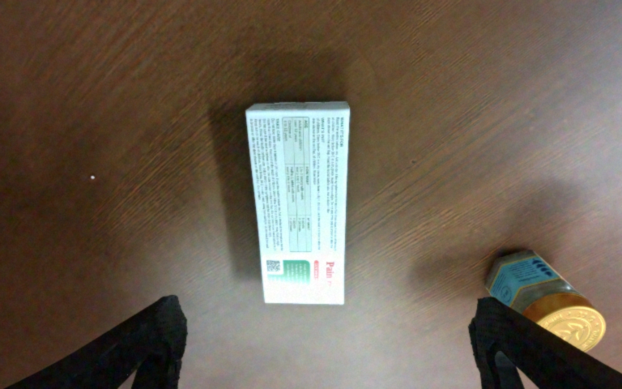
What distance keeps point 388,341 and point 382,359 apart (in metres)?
0.020

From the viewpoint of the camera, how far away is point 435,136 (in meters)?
0.183

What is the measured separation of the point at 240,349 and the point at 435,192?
193 millimetres

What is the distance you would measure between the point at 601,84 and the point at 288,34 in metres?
0.166

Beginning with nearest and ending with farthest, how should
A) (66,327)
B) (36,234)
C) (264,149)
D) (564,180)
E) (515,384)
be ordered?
1. (515,384)
2. (264,149)
3. (564,180)
4. (36,234)
5. (66,327)

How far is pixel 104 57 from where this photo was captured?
0.172 m

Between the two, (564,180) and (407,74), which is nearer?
(407,74)

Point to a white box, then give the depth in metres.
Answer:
[290, 140], 0.161 metres

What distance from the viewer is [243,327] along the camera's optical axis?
248 mm

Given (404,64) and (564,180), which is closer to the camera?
(404,64)

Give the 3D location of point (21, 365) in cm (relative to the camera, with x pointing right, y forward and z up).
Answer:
(-24.9, 27.6, -14.7)

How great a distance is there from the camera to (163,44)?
0.554 ft

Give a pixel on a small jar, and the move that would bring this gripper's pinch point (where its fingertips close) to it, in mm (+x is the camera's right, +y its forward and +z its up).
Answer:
(521, 284), offset (118, 95, -21)

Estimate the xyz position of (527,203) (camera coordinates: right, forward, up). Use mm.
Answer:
(133, 197, -5)

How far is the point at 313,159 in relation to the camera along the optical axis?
0.165 meters

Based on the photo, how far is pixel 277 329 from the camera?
0.813ft

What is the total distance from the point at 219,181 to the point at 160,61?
7.3cm

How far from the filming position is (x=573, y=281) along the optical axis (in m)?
0.219

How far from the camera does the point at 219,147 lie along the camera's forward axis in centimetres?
19.1
